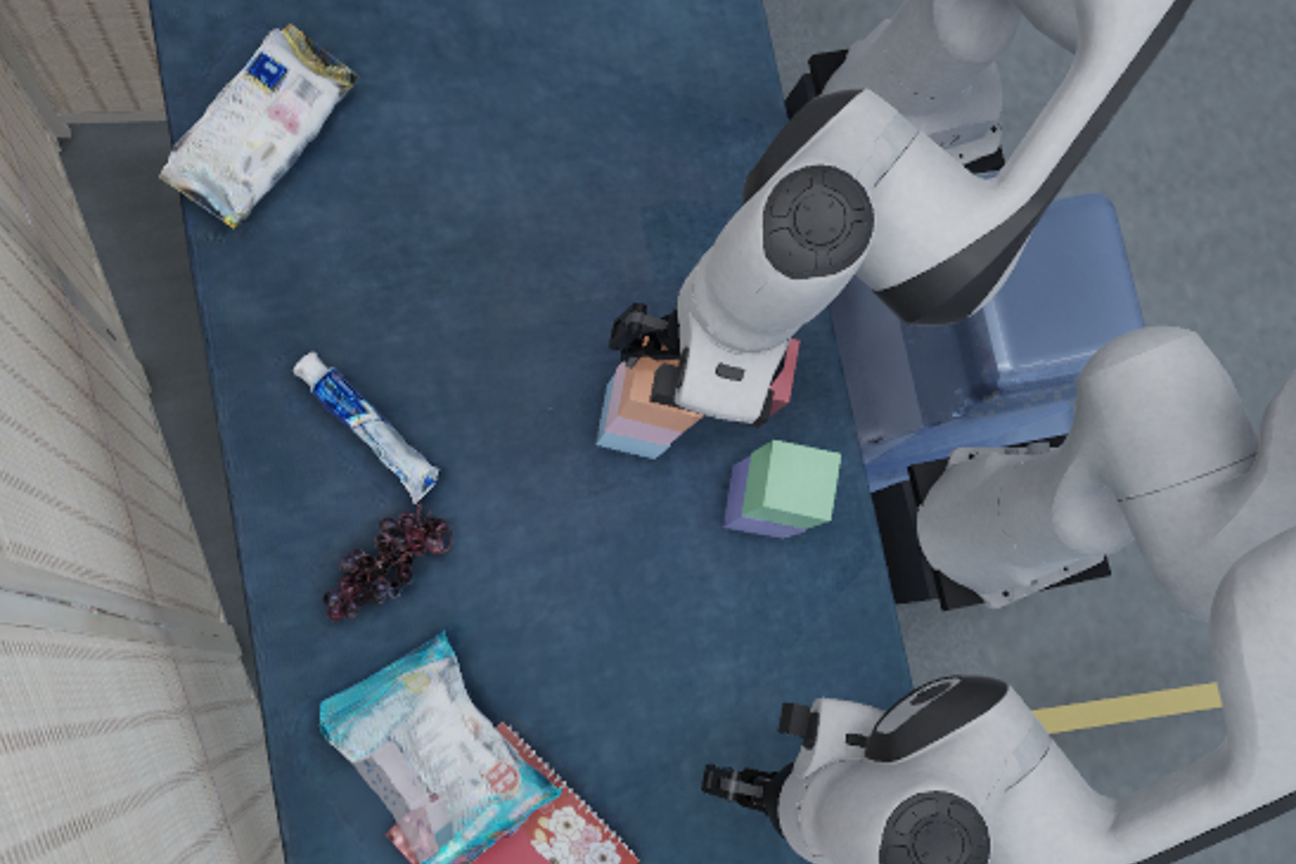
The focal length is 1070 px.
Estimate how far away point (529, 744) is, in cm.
116.0
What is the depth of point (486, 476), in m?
1.187
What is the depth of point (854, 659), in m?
1.205
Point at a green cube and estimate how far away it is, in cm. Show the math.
Location: (771, 488)
Opposite edges: (748, 476), (833, 493)
Apparent span = sqrt((833 - 748)^2 + (493 - 476)^2) = 87 px
Real span: about 8.8 cm
Depth = focal length * real span / apparent span = 1070 * 8.8 / 87 = 108.2 cm
